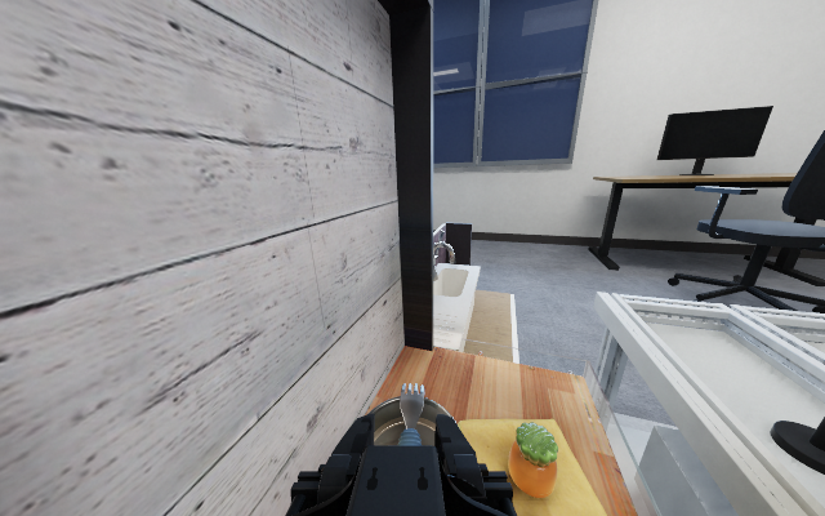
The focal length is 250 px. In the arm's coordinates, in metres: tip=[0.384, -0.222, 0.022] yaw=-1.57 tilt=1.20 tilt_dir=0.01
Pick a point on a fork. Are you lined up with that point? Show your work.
Fork: at (411, 417)
Going straight down, the gripper lands at: (407, 497)
Gap right in the picture ≈ 0.002 m
Gap up in the picture ≈ 0.070 m
Picture right, in the arm's axes = (cos(yaw), sin(yaw)) = (cos(-1.57), sin(-1.57)) = (0.001, -1.000)
Picture up, in the arm's axes = (-sin(yaw), cos(yaw)) = (1.000, 0.001)
Move = gap right · picture right + gap up · picture up = 0.002 · (0.001, -1.000) + 0.070 · (1.000, 0.001) = (0.070, -0.002) m
Goal = tip + move = (0.384, -0.222) + (0.070, -0.002) = (0.454, -0.224) m
Length of the move = √(0.070² + (-0.002)²) = 0.070 m
Lined up (within 0.02 m)? 0.070 ≥ 0.02, so no
